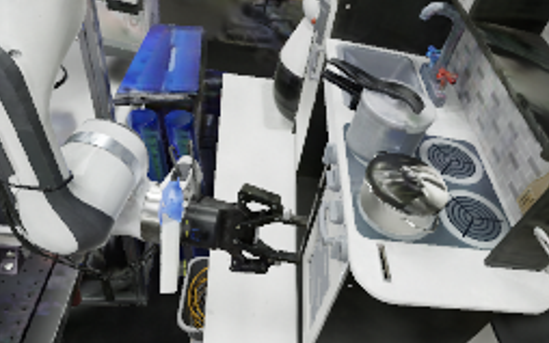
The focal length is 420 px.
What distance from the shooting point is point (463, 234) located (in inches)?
22.96

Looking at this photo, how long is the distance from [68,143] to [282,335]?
661 mm

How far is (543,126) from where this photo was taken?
16.84 inches

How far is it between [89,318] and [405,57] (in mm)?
1622

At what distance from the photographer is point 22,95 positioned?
400 millimetres

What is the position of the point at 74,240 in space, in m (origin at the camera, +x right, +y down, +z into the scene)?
(-0.213, 0.079, 0.491)

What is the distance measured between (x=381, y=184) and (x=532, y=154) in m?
0.263

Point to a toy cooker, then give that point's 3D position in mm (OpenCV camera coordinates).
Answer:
(405, 104), at (205, -100, 628)

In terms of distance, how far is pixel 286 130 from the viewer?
5.086 ft

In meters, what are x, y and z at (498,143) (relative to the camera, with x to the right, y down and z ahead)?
(0.399, -0.048, 0.697)

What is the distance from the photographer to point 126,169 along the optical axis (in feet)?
1.807

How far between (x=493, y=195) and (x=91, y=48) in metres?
0.937

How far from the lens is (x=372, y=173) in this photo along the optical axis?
564 mm

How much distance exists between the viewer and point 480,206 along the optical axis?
0.632 meters

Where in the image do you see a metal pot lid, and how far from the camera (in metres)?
[387,177], 0.556 metres

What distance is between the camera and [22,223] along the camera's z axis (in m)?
0.488
